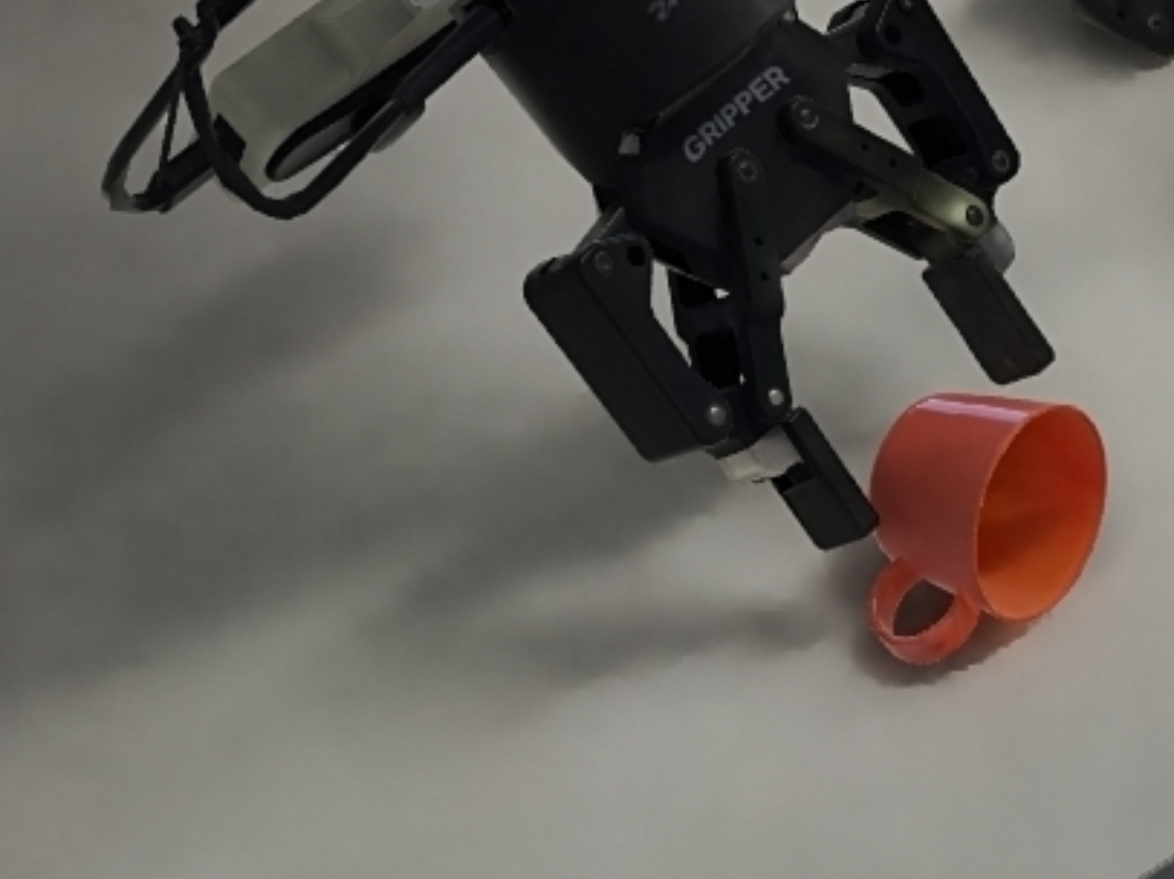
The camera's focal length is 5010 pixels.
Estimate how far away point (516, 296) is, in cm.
139.4
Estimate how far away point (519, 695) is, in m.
1.28
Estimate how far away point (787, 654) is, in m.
1.29
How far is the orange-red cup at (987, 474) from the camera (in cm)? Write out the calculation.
Actual size ≈ 5.6 cm
Edge pixels: (987, 396), (987, 612)
Size in the image = 612 - 396 = 216 px
Distance from the camera = focal length * actual size / size in the image = 5010 * 5.6 / 216 = 129.9 cm
